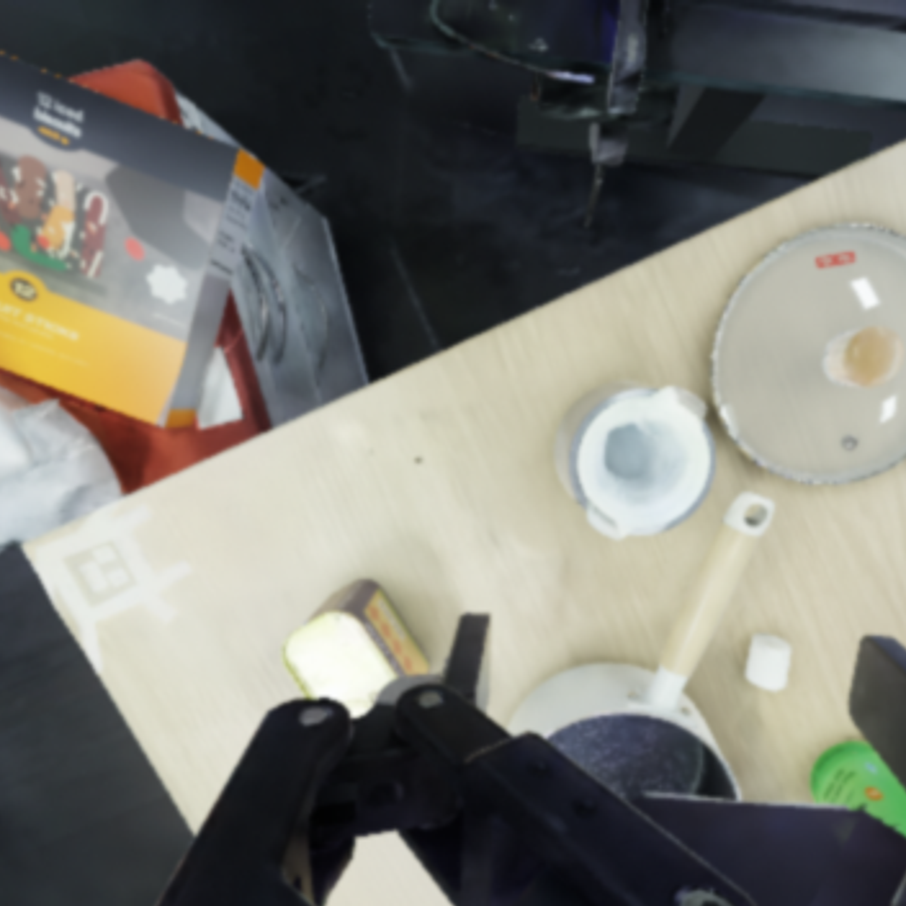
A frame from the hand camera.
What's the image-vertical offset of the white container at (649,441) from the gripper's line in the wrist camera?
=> 0.9cm up.
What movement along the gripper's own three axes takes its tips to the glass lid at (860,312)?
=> Roughly 16.6cm right, 9.0cm up and 28.6cm forward.
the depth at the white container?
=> 42.6cm.
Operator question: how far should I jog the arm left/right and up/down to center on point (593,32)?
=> Move the gripper 0.6cm left and 27.0cm up.
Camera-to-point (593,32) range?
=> 42.7cm.
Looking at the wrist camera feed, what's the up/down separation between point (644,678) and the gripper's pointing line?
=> A correction of 15.9cm down.
